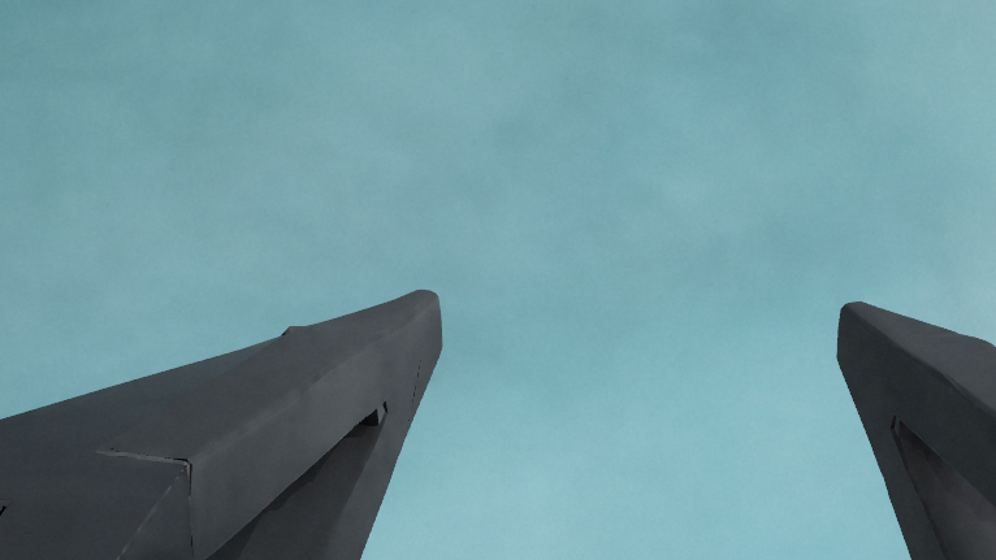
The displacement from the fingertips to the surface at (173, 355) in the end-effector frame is 11.8 cm to the left, 6.9 cm down and 8.0 cm forward.
